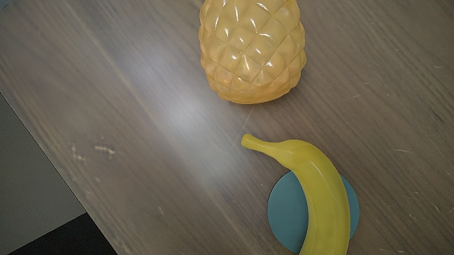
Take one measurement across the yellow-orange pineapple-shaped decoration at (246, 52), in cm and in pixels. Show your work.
Real span ~ 7.6 cm
Edge pixels: (202, 52), (304, 52)
Span in the image = 304 - 202 = 102 px
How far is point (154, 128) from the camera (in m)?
0.245
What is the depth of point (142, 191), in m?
0.244
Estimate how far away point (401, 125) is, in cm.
23.7
